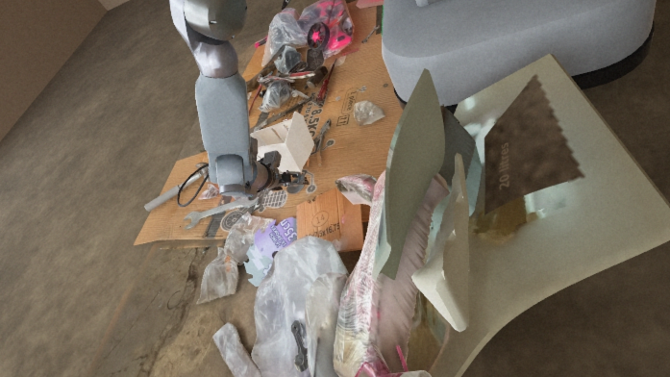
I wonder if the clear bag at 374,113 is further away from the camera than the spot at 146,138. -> No
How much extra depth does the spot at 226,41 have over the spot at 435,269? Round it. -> Around 25 centimetres
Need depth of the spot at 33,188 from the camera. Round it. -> Around 201 centimetres
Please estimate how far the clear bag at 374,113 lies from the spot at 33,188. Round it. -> Around 182 centimetres
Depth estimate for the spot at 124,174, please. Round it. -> Around 171 centimetres
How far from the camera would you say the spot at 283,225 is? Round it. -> Around 111 centimetres
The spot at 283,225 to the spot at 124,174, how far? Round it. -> Around 98 centimetres
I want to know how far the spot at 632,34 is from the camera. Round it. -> Around 84 centimetres
